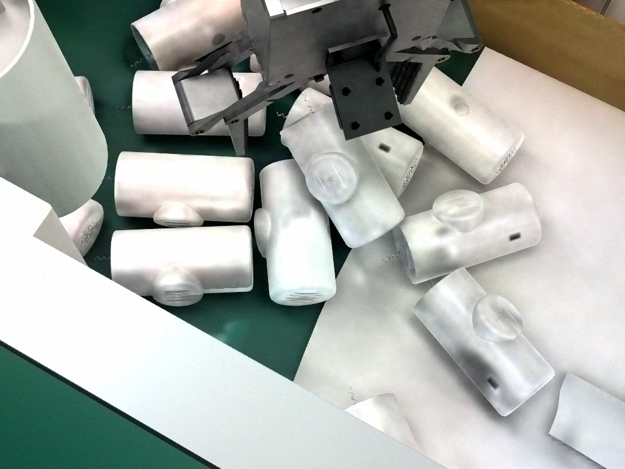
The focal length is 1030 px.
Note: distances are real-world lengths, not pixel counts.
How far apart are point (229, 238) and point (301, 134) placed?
84mm

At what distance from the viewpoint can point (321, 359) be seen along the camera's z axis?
0.698 meters

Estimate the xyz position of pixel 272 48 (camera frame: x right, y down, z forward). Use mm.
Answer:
(-16, -76, 422)

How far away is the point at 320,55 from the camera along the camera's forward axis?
0.450 meters

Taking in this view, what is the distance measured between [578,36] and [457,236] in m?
0.207

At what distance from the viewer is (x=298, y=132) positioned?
2.193 feet

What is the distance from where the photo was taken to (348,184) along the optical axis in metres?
0.666

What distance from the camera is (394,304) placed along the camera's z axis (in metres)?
0.712

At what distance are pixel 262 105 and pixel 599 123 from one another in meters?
0.349

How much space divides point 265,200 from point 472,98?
16.1 centimetres

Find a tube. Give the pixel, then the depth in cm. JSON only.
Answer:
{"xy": [360, 189], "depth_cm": 67.3}

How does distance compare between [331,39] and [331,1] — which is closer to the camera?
[331,1]

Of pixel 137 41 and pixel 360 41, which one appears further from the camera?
pixel 137 41

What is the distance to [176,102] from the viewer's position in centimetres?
72.0

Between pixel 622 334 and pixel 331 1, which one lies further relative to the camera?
pixel 622 334

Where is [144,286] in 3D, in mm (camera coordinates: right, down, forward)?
(-111, 34, 684)

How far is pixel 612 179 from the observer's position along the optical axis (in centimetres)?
74.6

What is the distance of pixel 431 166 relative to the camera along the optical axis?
74.9 centimetres
